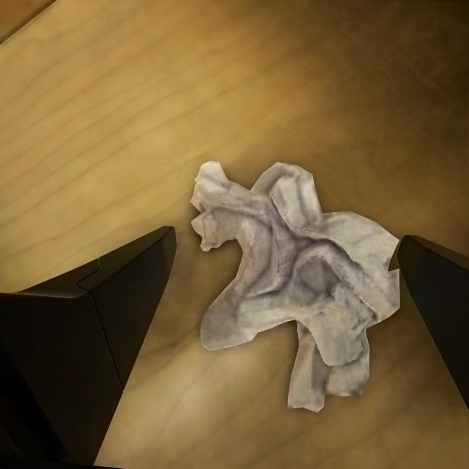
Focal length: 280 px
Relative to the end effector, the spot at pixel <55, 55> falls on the left.
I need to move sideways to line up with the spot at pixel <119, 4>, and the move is 99 millimetres to the left.
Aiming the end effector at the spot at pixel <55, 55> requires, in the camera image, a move up.
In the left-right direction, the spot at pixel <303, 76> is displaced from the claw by 11 millimetres to the right.
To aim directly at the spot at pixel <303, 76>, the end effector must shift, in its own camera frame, up.
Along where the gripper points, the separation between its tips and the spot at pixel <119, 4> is 115 millimetres.
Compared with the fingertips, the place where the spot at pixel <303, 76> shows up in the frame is higher.
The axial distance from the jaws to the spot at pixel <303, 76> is 83 millimetres.
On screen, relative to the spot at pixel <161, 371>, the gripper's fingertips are higher.
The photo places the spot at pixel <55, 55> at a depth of 170 millimetres.
